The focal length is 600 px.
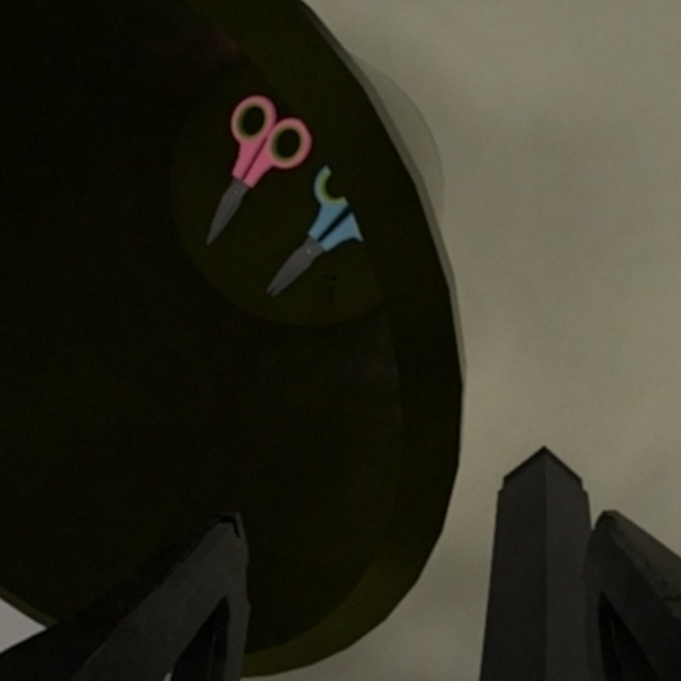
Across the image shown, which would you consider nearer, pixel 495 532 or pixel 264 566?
pixel 264 566

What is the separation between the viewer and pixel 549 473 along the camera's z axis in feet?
1.432

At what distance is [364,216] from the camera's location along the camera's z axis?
126mm

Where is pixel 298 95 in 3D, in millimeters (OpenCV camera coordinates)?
(-10, -51, 118)

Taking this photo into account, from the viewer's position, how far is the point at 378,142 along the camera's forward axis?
118mm

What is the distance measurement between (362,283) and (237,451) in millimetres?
166

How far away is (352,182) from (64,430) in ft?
0.906

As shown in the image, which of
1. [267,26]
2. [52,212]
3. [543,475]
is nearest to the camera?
[267,26]

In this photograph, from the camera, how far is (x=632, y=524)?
8.0 centimetres

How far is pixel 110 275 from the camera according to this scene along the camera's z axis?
1.317 ft

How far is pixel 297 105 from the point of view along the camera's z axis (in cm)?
11.9

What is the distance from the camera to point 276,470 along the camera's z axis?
320mm

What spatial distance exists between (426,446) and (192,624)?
85mm

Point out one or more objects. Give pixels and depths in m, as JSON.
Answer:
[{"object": "dark green bin", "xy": [30, 178], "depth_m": 0.314}, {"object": "scissors", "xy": [341, 230], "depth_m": 0.426}]

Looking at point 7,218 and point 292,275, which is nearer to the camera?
point 7,218

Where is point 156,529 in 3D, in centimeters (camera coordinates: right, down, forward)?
(-10.0, 9.8, 29.8)

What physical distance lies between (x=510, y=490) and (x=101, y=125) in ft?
1.339

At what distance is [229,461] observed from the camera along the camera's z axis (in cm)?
34.2
